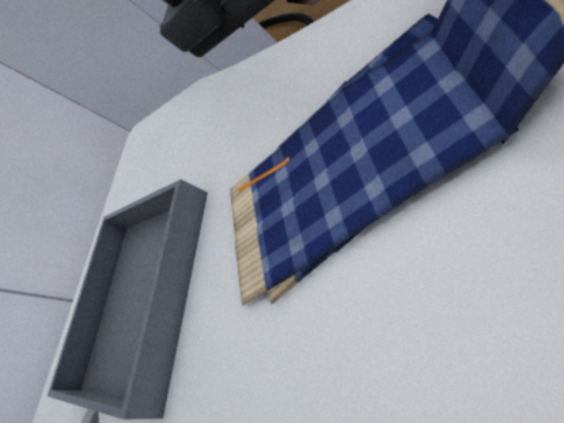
1. Which is at a greater distance from the camera, the point at (97, 212) or the blue plaid cloth near (295, 210)?
point at (97, 212)
2. Find the depth of the box near (137, 286). (Unit: mm)
480
3. Determine whether the point at (358, 150) or the point at (442, 299) is closer to the camera.
point at (442, 299)
4. If you stretched a string from the blue plaid cloth near (295, 210) straight to the box near (137, 286), how long would it be? (Unit: mm)
276
5. Is it the case that the point at (377, 219) lies farther from the camera than the point at (536, 359)? Write 1 for yes and 0 for no.
1
